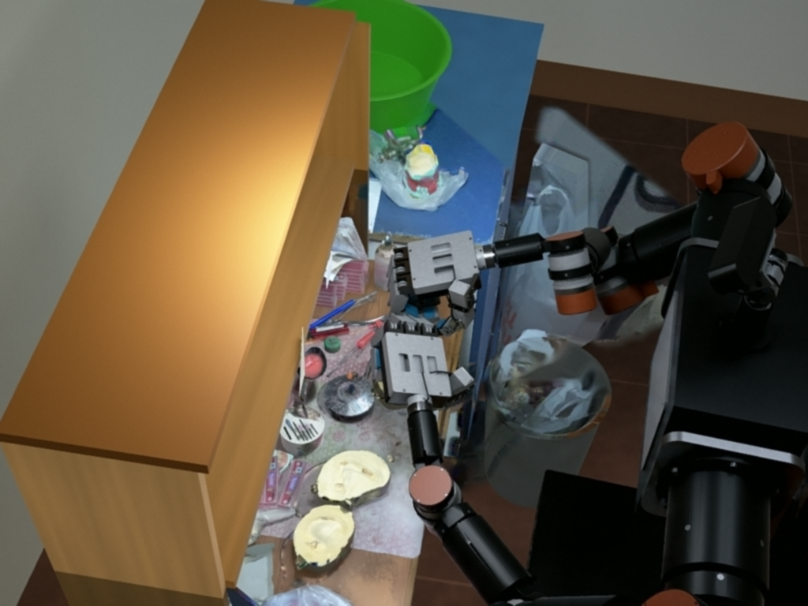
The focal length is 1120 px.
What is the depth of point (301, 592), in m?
1.744
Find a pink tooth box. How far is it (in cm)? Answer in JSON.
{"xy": [286, 500], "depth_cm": 185.0}
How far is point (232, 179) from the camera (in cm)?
154.4
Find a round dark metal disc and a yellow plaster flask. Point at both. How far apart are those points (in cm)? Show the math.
Round dark metal disc: pixel (341, 391), depth ≈ 198.3 cm
Yellow plaster flask: pixel (357, 484), depth ≈ 185.1 cm
Gap across the image ≈ 14.8 cm
Depth gap = 198.3 - 185.1 = 13.2 cm
Straight-line distance = sqrt(gap across the image^2 + depth gap^2) = sqrt(14.8^2 + 13.2^2) = 19.8 cm
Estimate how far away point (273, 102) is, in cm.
165.5
